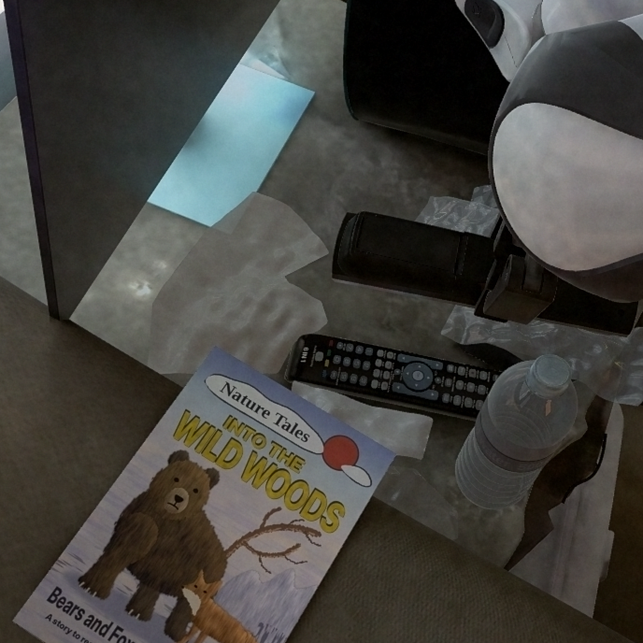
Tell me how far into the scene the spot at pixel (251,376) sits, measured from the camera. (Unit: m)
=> around 0.76 m
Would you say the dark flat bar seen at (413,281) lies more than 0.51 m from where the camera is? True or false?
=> true
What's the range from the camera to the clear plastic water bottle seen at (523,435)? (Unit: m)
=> around 0.76 m
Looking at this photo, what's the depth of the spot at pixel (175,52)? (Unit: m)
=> around 0.79 m
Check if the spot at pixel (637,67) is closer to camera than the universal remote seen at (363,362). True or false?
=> true
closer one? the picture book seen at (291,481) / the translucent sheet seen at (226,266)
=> the picture book
